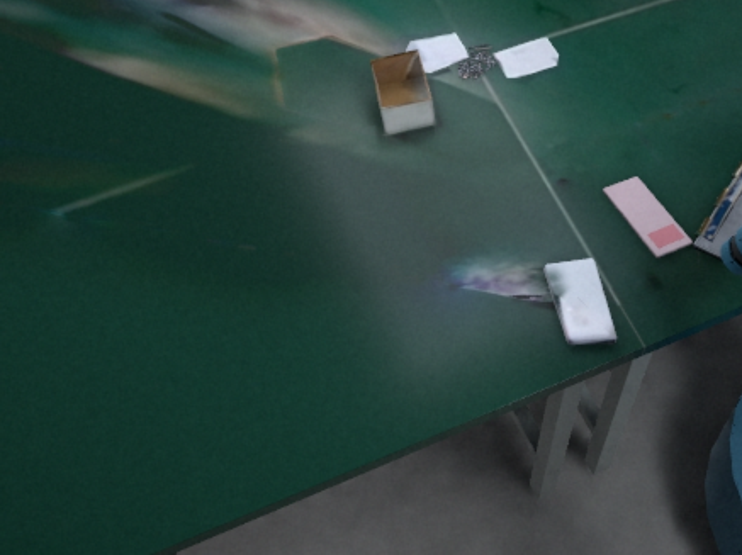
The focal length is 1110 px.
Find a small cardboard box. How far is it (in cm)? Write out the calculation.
Location: (398, 102)
Endpoints: (394, 54), (411, 128)
Span in pixels = √((411 - 394)² + (128 - 54)²) = 76 px
Physical span ≈ 13.4 cm
Distance = focal length × physical span / span in pixels = 1110 × 13.4 / 76 = 195.7 cm
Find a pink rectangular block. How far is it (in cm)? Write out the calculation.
Location: (635, 196)
Endpoints: (619, 182), (675, 251)
Span in pixels = √((675 - 619)² + (251 - 182)²) = 89 px
Physical span ≈ 15.0 cm
Distance = focal length × physical span / span in pixels = 1110 × 15.0 / 89 = 187.1 cm
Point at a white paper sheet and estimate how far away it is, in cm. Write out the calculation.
Location: (510, 60)
Endpoints: (501, 67), (555, 49)
Span in pixels = √((555 - 501)² + (67 - 49)²) = 57 px
Physical span ≈ 10.5 cm
Distance = focal length × physical span / span in pixels = 1110 × 10.5 / 57 = 204.5 cm
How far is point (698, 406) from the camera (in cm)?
240.3
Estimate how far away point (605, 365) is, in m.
1.648
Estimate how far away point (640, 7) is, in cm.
203.3
